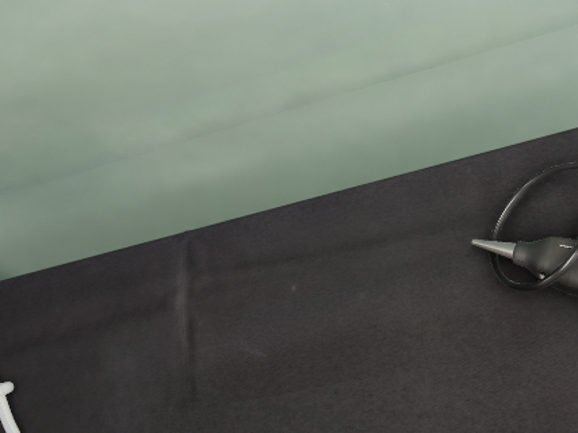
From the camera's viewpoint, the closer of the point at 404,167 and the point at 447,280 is the point at 447,280.
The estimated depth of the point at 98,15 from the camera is 0.76 m.
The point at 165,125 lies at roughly 0.92 m from the camera.
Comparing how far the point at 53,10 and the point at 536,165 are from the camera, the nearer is the point at 536,165.
